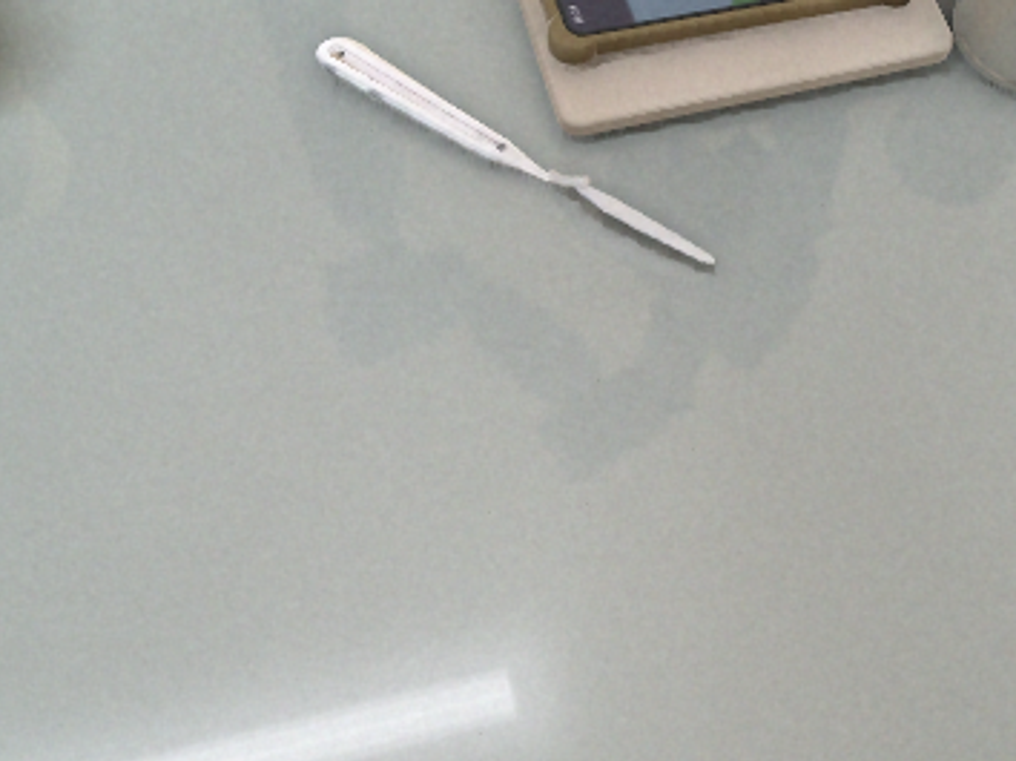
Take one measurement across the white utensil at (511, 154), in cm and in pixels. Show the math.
True size: about 18.2 cm
Opposite edges: (322, 46), (698, 261)
Size in pixels = sqrt((698 - 322)^2 + (261 - 46)^2) = 433 px
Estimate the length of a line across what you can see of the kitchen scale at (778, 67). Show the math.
True size: about 16.2 cm
Opposite edges: (540, 67), (914, 67)
Size in pixels = 914 - 540 = 374 px
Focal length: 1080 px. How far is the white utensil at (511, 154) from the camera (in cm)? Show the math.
Distance from the camera = focal length * true size / size in pixels = 1080 * 18.2 / 433 = 45.4 cm
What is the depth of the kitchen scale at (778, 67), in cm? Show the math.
Distance from the camera = focal length * true size / size in pixels = 1080 * 16.2 / 374 = 46.8 cm
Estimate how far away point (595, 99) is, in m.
0.443
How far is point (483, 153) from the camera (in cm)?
43.9
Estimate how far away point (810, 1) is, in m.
0.451
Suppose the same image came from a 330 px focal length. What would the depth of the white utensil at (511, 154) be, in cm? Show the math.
Distance from the camera = focal length * true size / size in pixels = 330 * 18.2 / 433 = 13.9 cm
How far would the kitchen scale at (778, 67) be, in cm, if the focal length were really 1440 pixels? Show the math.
Distance from the camera = focal length * true size / size in pixels = 1440 * 16.2 / 374 = 62.4 cm
